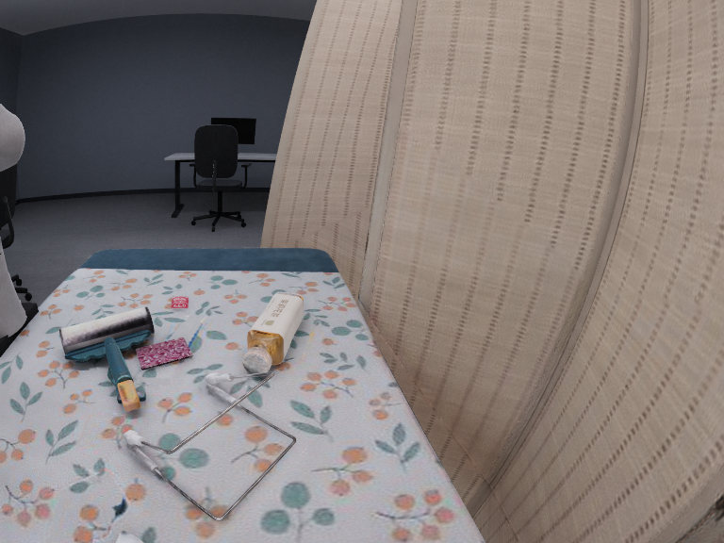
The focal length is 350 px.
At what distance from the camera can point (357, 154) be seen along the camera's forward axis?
1.099 meters

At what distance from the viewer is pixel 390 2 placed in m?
0.886

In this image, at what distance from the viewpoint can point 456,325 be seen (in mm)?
716

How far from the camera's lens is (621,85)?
1.445 ft

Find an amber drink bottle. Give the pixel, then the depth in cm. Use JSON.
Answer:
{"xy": [262, 334], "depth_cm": 49.4}

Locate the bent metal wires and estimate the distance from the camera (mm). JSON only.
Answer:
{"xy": [145, 460], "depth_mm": 294}

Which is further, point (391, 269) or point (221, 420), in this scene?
point (391, 269)

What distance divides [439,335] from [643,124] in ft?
1.915

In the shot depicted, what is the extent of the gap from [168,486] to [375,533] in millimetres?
221

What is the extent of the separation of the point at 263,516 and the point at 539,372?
613 mm

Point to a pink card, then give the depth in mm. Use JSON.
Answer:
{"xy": [170, 352], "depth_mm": 485}

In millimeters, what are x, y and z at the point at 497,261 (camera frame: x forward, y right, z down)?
(642, 262, -19)

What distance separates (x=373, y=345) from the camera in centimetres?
59.3

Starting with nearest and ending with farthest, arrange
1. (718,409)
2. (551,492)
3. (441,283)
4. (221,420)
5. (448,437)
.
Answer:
1. (718,409)
2. (221,420)
3. (551,492)
4. (441,283)
5. (448,437)

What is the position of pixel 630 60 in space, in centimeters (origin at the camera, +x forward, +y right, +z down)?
(41.5, 48.1, -37.8)

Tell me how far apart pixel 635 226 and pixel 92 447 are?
81.4 cm

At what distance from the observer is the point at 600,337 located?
1.591 ft

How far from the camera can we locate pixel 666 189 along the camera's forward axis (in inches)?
13.68

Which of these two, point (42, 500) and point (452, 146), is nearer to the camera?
point (42, 500)

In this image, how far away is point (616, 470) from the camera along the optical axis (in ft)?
1.062
